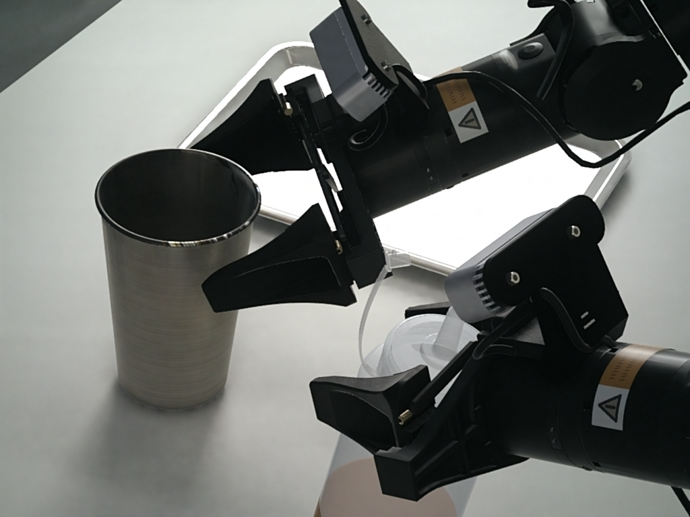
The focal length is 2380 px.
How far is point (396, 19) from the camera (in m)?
1.641
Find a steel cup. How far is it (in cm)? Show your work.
Location: (162, 236)
Endpoints: (138, 401), (187, 148)
Apparent size = √((187 - 138)² + (401 - 148)²) = 258 px
Real size ≈ 14.0 cm
Distance from the camera = focal length · real size / apparent size = 2380 · 14.0 / 258 = 129.1 cm
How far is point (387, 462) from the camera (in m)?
1.010
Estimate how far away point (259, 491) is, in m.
1.250
